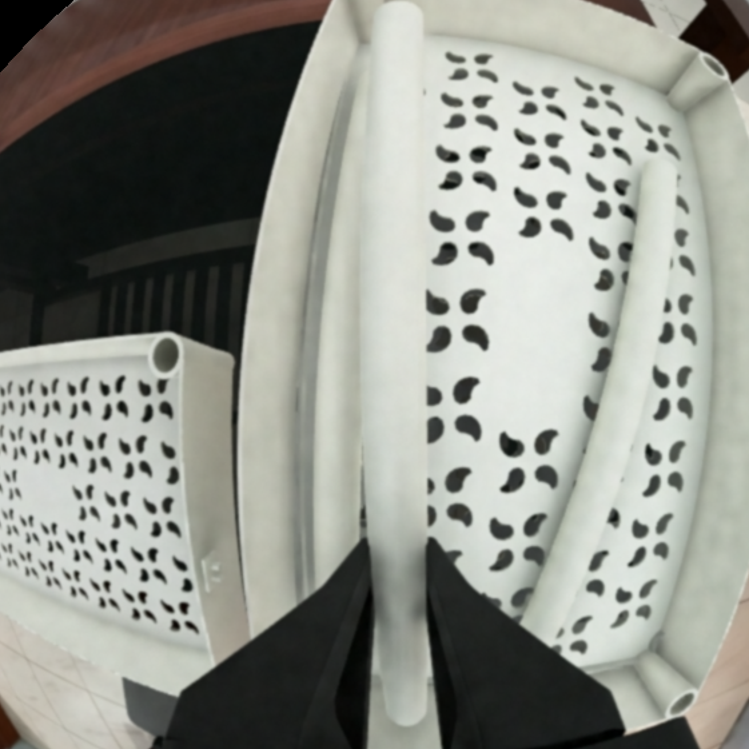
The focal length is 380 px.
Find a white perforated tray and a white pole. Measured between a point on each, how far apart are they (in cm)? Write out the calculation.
White perforated tray: pixel (204, 541), depth: about 15.0 cm
White pole: pixel (386, 423), depth: about 9.0 cm
Gap in the image plane: about 10.4 cm
Depth gap = 15.0 - 9.0 = 6.0 cm
Straight-line distance = sqrt(gap in the image plane^2 + depth gap^2) = sqrt(10.4^2 + 6.0^2) = 12.0 cm
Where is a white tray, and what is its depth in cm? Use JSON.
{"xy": [299, 467], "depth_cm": 13.4}
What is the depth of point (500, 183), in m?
0.130
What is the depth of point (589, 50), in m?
0.111
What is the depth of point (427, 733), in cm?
12.1
